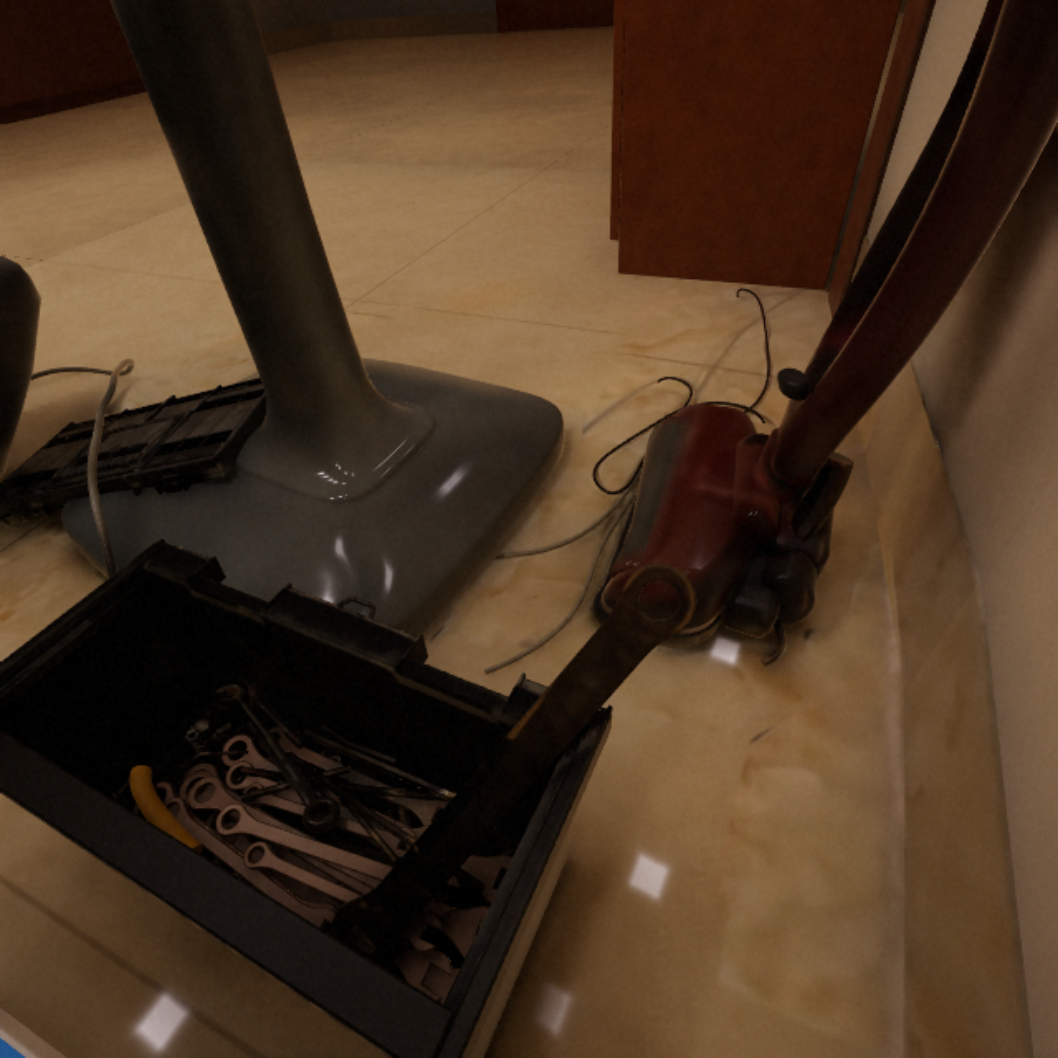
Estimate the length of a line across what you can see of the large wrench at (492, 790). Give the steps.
Real size ≈ 23.7 cm
Opposite edges: (367, 936), (681, 572)
Apparent size = √((681 − 367)² + (936 − 572)²) = 481 px
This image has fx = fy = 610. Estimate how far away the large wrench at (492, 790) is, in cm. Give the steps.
Distance = focal length × real size ÷ apparent size = 610 × 23.7 ÷ 481 = 30.1 cm
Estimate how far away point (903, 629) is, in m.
0.44
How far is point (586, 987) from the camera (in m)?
0.32
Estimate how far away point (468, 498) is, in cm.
53.8
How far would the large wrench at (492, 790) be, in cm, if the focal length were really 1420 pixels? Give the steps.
Distance = focal length × real size ÷ apparent size = 1420 × 23.7 ÷ 481 = 70.0 cm
